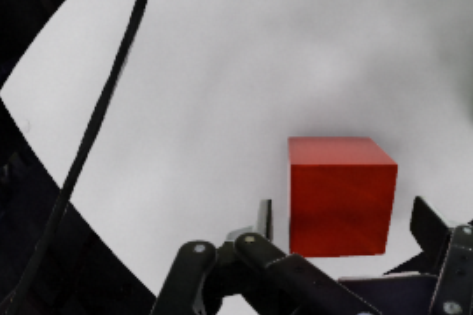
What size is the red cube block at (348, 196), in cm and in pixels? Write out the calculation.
Actual size ≈ 5.1 cm
Endpoints: (287, 196), (393, 196)
Apparent size = 393 − 287 = 106 px
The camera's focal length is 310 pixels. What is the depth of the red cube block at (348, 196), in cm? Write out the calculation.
Depth = focal length × actual size ÷ apparent size = 310 × 5.1 ÷ 106 = 14.9 cm
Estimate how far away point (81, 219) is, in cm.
127.3
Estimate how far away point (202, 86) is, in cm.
17.4
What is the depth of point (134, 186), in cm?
19.9
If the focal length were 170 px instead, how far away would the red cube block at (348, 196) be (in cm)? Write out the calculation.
Depth = focal length × actual size ÷ apparent size = 170 × 5.1 ÷ 106 = 8.2 cm
